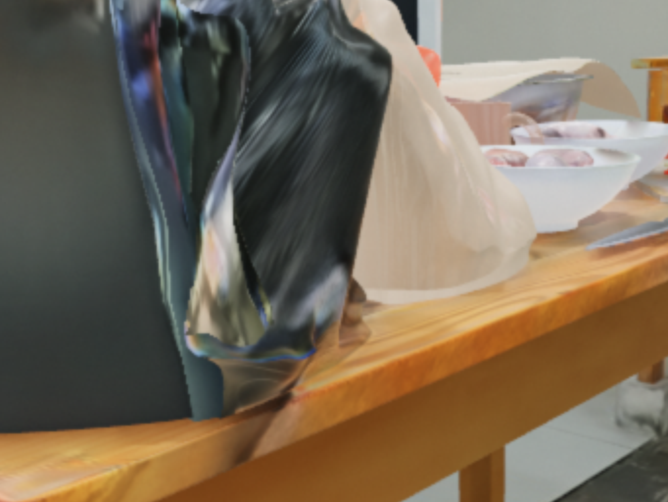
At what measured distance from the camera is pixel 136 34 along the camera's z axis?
17.78 inches

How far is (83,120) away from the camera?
1.442ft

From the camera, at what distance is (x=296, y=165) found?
496mm

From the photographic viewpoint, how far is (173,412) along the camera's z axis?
447 millimetres

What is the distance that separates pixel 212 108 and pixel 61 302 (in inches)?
4.15

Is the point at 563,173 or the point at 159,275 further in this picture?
the point at 563,173

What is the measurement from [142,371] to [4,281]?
6.7cm

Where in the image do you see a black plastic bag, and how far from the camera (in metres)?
[132,136], 0.444 metres

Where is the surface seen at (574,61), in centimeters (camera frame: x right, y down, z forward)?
(26.1, -20.5, 117.5)

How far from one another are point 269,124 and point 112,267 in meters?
0.101

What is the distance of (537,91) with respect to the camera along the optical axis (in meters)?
1.119

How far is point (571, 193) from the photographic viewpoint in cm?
80.7

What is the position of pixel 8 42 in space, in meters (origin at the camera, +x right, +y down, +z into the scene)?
(-0.134, -0.086, 0.435)

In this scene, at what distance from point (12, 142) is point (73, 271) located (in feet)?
0.191

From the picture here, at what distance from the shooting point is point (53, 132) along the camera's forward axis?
436 mm

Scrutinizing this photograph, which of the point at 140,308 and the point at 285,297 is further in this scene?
the point at 285,297

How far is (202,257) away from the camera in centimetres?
45.1

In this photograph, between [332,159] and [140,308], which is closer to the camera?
[140,308]
